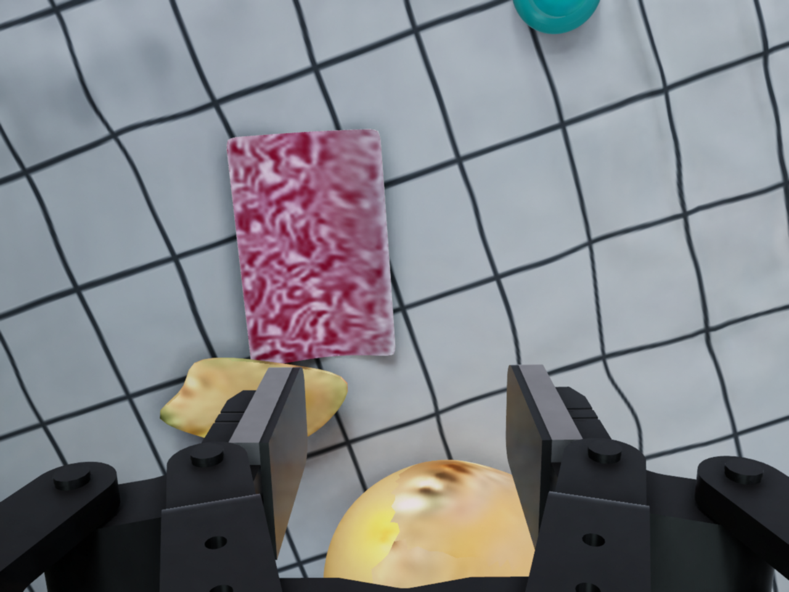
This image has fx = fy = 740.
**I need the distance from the fingertips to point (235, 141). I need it in centimeters.**
about 14.5 centimeters

**Looking down the gripper's axis, how far ahead of the tips is the pink marbled block at pixel (321, 298), in centimeters?**
about 13.2 centimeters

**What is the lateral distance, with direction, from the gripper tips to the pink marbled block at pixel (321, 298), in centimeters?**
left: 3.2 centimeters

**Compute the distance along the gripper's forward axis from the finger tips to point (564, 4). I need it in centimeters.**
about 12.5 centimeters

**Forward distance along the gripper's pointing direction, fingertips to point (234, 164), in centimeters?**
about 12.2 centimeters

